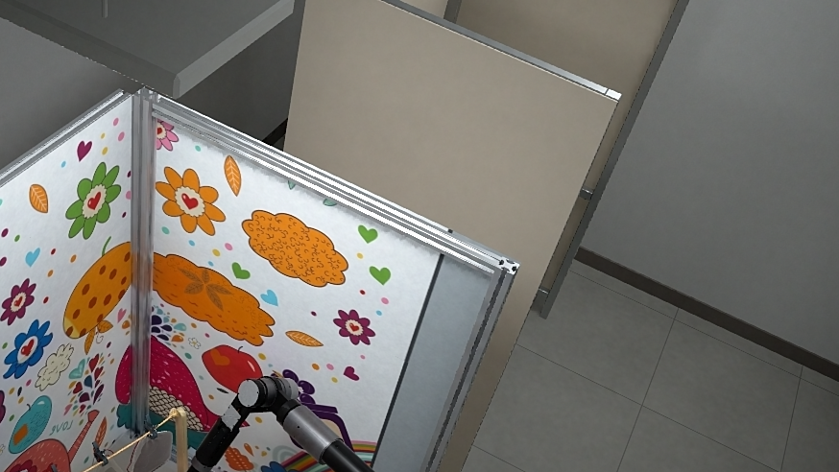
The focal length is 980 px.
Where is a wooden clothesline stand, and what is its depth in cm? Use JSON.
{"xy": [182, 454], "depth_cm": 220.5}
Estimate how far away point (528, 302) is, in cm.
268.6
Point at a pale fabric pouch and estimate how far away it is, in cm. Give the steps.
Location: (151, 448)
Edges: (126, 468), (172, 438)
Span in pixels = √((172 - 126)² + (468 - 438)²) = 55 px
Physical span ≈ 11.5 cm
Depth = focal length × physical span / span in pixels = 980 × 11.5 / 55 = 204.9 cm
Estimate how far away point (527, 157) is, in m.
2.417
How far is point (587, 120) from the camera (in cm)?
228.6
